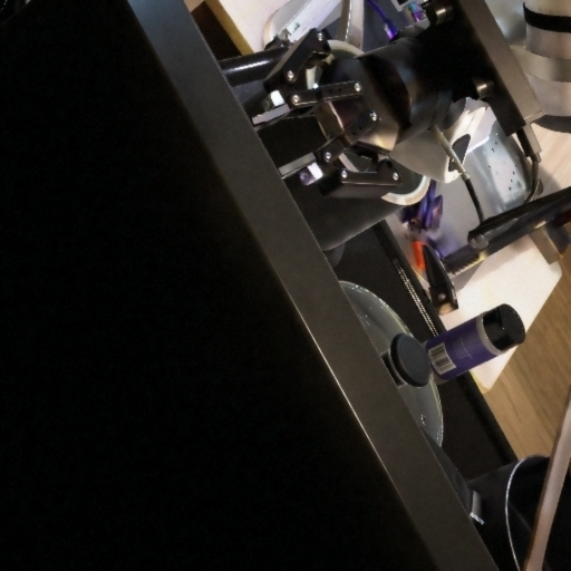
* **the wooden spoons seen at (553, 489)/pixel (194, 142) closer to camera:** Pixel (194, 142)
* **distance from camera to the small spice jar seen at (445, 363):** 1.5 m
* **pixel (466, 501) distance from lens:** 1.3 m
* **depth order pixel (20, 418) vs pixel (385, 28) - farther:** Pixel (385, 28)
